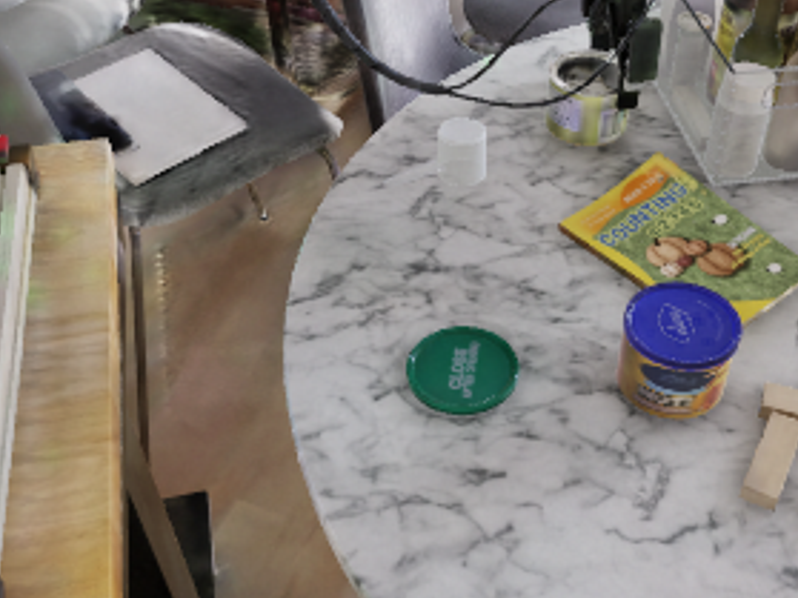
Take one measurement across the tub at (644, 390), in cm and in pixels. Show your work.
Actual size ≈ 8.0 cm
Edge pixels: (617, 368), (723, 394)
Size in the image = sqrt((723 - 617)^2 + (394 - 368)^2) = 109 px
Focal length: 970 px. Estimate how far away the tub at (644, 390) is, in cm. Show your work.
Depth = focal length * actual size / size in the image = 970 * 8.0 / 109 = 71.2 cm
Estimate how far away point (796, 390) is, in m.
0.732
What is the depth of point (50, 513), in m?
0.675
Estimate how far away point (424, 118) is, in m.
0.998
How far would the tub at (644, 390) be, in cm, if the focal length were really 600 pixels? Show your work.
Depth = focal length * actual size / size in the image = 600 * 8.0 / 109 = 44.0 cm
